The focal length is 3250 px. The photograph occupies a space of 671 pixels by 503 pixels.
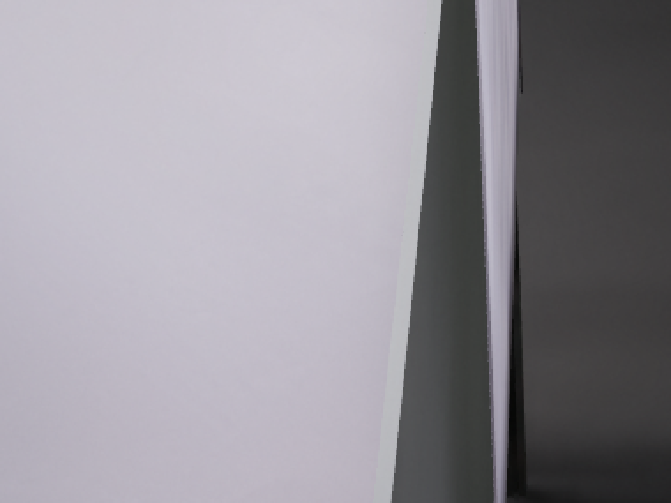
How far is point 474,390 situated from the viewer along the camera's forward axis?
9.095ft

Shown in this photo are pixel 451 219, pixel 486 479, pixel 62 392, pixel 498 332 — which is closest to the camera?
pixel 451 219

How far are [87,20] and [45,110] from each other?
4.18 inches

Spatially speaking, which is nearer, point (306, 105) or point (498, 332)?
point (306, 105)

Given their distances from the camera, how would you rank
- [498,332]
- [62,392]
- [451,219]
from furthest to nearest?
[498,332], [62,392], [451,219]

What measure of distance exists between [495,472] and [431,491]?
106.5 cm

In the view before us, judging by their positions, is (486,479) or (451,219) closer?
(451,219)

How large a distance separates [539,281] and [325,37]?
2.300 metres

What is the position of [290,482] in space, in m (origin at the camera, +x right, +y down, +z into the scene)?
(-0.045, 0.232, 3.266)

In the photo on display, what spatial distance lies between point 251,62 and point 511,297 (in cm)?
95.3

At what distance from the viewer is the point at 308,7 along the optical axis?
299.3 cm

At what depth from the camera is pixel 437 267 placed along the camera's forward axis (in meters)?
2.265

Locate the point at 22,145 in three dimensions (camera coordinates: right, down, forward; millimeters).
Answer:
(-298, -101, 3091)

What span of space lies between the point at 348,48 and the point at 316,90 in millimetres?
54

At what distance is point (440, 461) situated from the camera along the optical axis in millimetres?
2282

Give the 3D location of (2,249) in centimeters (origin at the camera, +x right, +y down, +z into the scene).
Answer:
(-32.3, -0.2, 315.2)

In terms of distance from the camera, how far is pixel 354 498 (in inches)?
128.72

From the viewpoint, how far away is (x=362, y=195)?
308.9 centimetres

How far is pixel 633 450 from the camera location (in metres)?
4.833

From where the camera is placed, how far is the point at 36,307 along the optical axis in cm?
318.3

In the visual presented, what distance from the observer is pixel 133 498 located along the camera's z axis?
3.292 meters

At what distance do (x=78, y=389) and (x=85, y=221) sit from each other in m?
0.194
